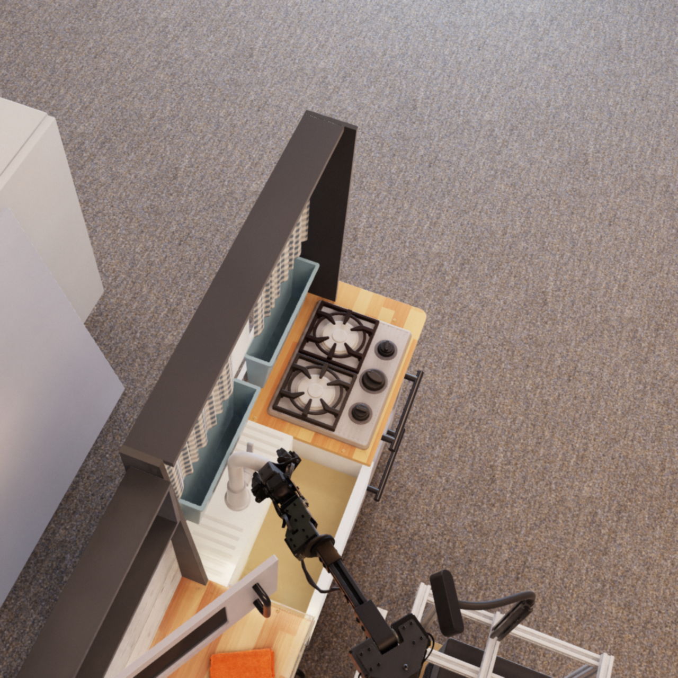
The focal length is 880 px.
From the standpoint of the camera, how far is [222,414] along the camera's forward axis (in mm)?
1617

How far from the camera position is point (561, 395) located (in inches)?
96.47

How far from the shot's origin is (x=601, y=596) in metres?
2.170

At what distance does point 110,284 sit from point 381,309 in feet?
3.192

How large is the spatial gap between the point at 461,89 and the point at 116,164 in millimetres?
1199

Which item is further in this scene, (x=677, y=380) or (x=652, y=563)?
(x=677, y=380)

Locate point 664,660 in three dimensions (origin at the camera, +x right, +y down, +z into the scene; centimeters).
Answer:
(77.8, 76.8, 210.2)

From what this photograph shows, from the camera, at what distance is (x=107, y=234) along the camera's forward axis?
2.619 m

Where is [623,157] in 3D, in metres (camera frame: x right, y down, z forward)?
(0.947, -0.604, 2.930)

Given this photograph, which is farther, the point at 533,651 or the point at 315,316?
the point at 533,651

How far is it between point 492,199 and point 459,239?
200 millimetres

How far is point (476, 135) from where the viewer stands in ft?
9.623

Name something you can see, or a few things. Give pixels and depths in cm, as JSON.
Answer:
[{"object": "microwave door", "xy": [171, 658], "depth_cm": 113.7}, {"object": "tap spout", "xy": [240, 459], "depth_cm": 148.4}]

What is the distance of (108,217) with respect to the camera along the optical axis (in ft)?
8.699

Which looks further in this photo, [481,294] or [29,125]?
[481,294]

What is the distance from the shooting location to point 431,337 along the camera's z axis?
2.517 metres

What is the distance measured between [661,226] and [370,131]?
98.4 centimetres

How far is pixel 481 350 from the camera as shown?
8.224 feet
